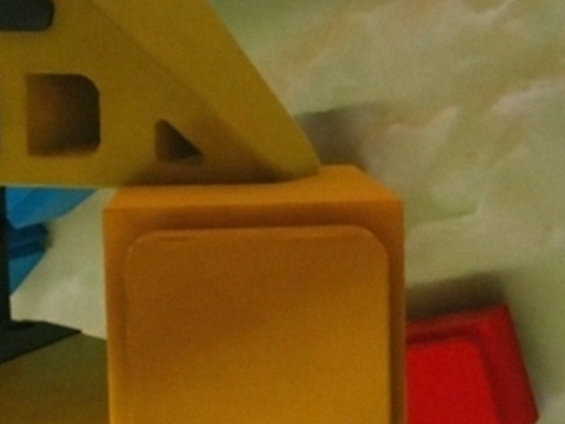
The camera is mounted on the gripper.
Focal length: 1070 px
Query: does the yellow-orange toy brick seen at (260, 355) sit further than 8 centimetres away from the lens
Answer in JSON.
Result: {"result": true}
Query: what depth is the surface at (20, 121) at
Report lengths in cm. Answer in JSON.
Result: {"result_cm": 12.9}
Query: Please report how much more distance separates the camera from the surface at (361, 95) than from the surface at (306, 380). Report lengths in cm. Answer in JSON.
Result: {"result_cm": 18.8}
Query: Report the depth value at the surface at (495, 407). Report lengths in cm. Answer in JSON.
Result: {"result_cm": 26.9}
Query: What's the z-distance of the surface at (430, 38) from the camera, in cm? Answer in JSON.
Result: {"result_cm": 28.5}
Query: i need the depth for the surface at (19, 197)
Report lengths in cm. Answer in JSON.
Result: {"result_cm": 31.6}
